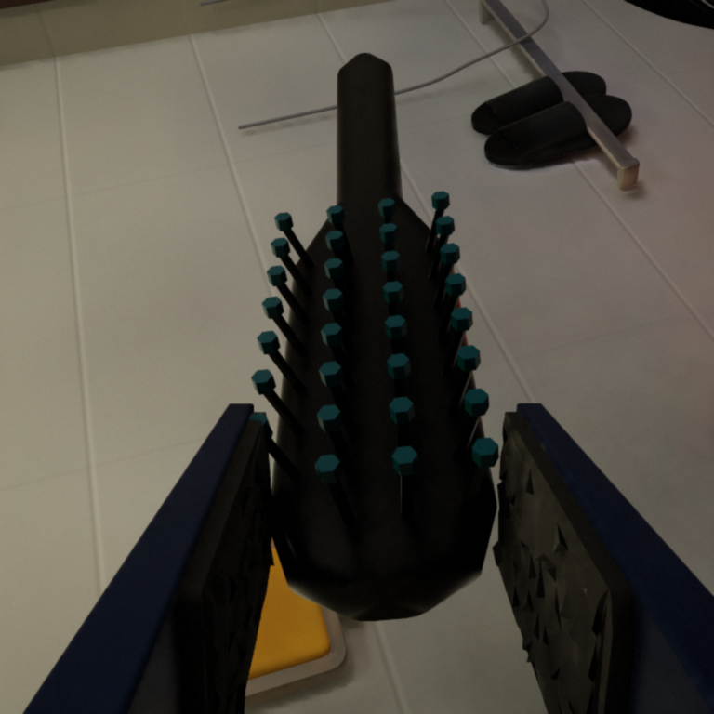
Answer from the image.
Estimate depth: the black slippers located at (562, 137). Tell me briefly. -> Around 140 centimetres.
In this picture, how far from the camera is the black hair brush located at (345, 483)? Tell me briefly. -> 12 centimetres from the camera.
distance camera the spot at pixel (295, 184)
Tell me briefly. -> It's roughly 141 centimetres from the lens.
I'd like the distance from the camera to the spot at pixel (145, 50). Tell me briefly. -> Depth: 174 centimetres.
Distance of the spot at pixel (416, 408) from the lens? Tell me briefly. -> About 13 centimetres from the camera.
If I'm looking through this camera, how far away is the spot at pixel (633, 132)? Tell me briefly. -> 148 centimetres.
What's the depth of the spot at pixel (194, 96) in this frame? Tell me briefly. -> Its depth is about 161 centimetres.
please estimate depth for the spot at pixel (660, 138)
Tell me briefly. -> Somewhere near 146 centimetres.
